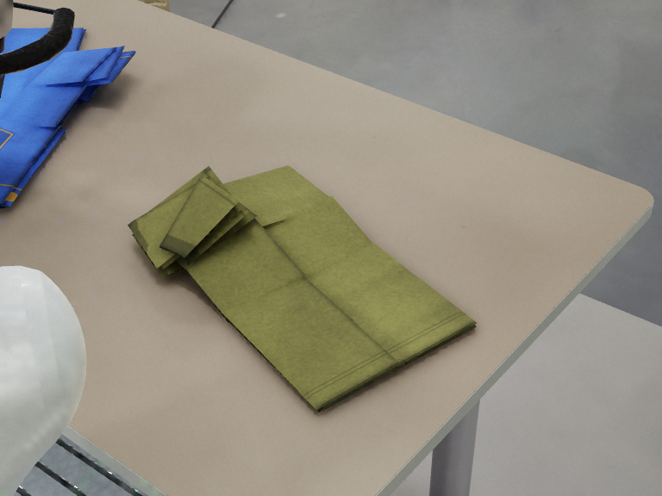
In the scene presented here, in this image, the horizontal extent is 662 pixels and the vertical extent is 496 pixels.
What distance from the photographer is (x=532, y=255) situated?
39.42 inches

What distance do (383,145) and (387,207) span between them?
12.0cm

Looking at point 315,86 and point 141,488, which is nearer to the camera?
point 141,488

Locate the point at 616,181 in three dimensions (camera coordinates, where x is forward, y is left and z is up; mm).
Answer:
(1101, -304, 71)

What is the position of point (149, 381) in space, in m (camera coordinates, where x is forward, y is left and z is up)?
(0.869, 0.152, -0.113)

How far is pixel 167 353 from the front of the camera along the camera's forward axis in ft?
2.942

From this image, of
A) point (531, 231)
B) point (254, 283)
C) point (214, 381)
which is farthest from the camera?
point (531, 231)

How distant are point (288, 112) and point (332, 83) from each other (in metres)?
0.088

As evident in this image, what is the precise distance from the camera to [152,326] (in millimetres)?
924

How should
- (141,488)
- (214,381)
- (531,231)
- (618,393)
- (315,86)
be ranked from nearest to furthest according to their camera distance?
(141,488)
(214,381)
(531,231)
(315,86)
(618,393)

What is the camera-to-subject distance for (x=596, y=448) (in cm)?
196.9

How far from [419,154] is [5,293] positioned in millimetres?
661

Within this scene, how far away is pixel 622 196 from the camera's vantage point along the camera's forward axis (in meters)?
1.078

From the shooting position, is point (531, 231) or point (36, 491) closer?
point (36, 491)

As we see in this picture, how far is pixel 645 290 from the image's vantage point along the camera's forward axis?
2.336m

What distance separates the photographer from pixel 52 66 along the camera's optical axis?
126.7cm

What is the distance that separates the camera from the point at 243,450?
80.8 cm

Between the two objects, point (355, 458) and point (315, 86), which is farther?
point (315, 86)

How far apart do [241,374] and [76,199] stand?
0.323 m

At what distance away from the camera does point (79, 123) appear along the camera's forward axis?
1206mm

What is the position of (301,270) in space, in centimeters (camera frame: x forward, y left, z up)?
(95.8, 2.8, -2.1)

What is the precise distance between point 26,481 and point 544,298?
512 mm

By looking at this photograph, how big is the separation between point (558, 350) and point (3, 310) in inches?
69.59
